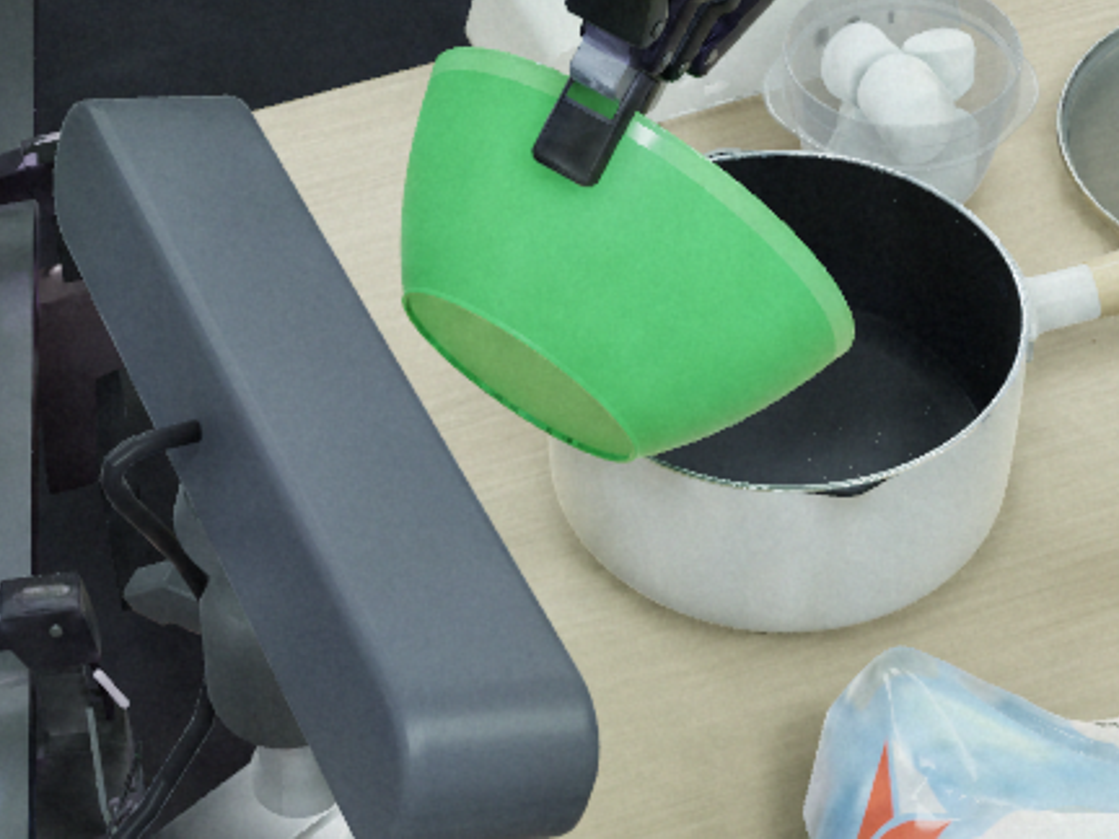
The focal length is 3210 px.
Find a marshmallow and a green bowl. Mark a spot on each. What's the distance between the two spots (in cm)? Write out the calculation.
Marshmallow: at (853, 63), depth ≈ 122.3 cm
Green bowl: at (695, 348), depth ≈ 94.7 cm
Difference across the image ≈ 13.1 cm
Depth difference = 122.3 - 94.7 = 27.6 cm
Distance = sqrt(difference across the image^2 + depth difference^2) = sqrt(13.1^2 + 27.6^2) = 30.6 cm
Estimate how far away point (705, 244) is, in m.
0.94
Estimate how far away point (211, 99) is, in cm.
59.7
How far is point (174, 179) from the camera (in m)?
0.57
